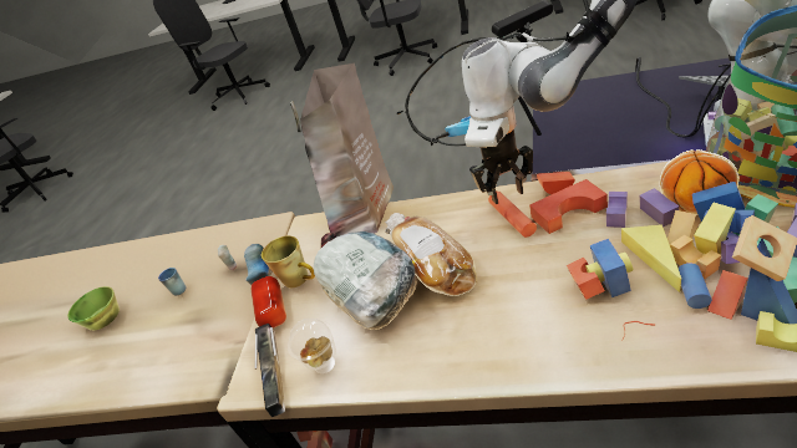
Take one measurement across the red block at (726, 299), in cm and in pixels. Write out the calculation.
Real size ≈ 7.5 cm
Opposite edges: (721, 315), (737, 274)
Size in the image = √((737 - 721)² + (315 - 274)²) = 44 px
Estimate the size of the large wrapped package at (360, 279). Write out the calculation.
Real size ≈ 17.2 cm
Opposite edges: (337, 306), (392, 243)
Size in the image = √((392 - 337)² + (306 - 243)²) = 84 px
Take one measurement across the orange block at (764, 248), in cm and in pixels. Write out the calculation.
Real size ≈ 7.4 cm
Opposite edges: (754, 269), (775, 227)
Size in the image = √((775 - 754)² + (269 - 227)²) = 47 px
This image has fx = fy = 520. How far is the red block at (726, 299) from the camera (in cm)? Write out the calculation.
Depth = focal length · real size / size in the image = 520 · 7.5 / 44 = 88.6 cm
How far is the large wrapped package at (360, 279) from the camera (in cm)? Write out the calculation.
Depth = focal length · real size / size in the image = 520 · 17.2 / 84 = 106.5 cm
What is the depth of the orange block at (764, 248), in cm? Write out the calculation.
Depth = focal length · real size / size in the image = 520 · 7.4 / 47 = 81.9 cm
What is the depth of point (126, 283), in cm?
142.0
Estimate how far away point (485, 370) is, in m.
0.920
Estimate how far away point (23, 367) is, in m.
1.257
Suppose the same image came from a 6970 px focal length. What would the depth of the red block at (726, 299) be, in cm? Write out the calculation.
Depth = focal length · real size / size in the image = 6970 · 7.5 / 44 = 1188.1 cm
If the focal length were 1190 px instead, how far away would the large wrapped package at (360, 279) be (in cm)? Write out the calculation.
Depth = focal length · real size / size in the image = 1190 · 17.2 / 84 = 243.7 cm
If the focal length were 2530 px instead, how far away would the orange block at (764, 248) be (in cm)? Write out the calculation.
Depth = focal length · real size / size in the image = 2530 · 7.4 / 47 = 398.3 cm
